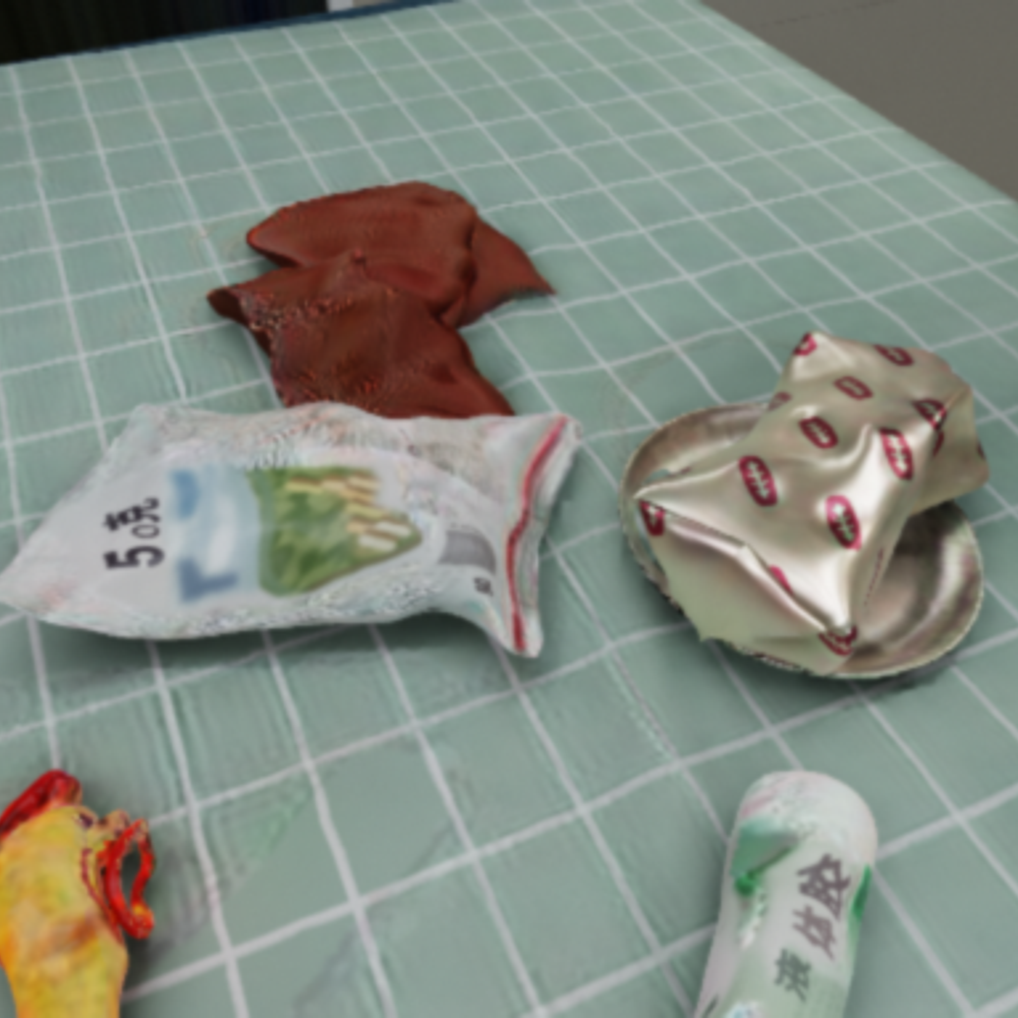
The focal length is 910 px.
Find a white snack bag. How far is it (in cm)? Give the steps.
Pixel: (311, 494)
Edge pixels: (50, 511), (542, 534)
Apparent size = sqrt((542 - 50)^2 + (534 - 511)^2) = 493 px
Physical size ≈ 18.2 cm
Depth = focal length * physical size / apparent size = 910 * 18.2 / 493 = 33.6 cm
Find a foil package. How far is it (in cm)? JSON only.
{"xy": [796, 592], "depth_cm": 28.9}
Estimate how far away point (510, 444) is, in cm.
36.0
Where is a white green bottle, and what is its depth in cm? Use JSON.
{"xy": [793, 860], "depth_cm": 25.1}
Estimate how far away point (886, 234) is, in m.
0.515
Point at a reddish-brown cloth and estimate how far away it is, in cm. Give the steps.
Pixel: (401, 277)
Edge pixels: (207, 299), (530, 299)
Apparent size = 530 - 207 = 323 px
Physical size ≈ 16.1 cm
Depth = focal length * physical size / apparent size = 910 * 16.1 / 323 = 45.4 cm
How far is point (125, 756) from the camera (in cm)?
30.4
